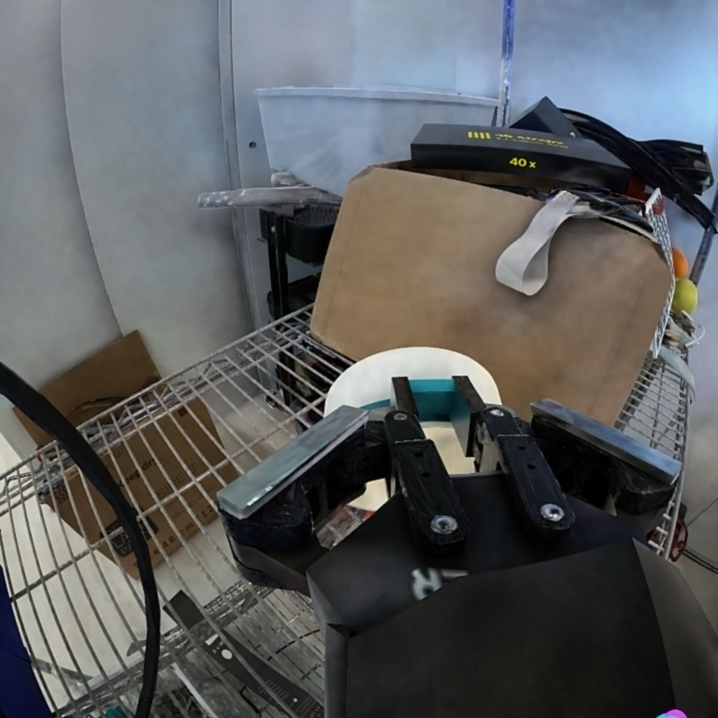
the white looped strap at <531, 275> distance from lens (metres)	0.302
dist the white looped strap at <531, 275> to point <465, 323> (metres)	0.082
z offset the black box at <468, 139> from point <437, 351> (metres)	0.157
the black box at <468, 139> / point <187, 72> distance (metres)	0.807
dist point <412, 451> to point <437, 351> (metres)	0.115
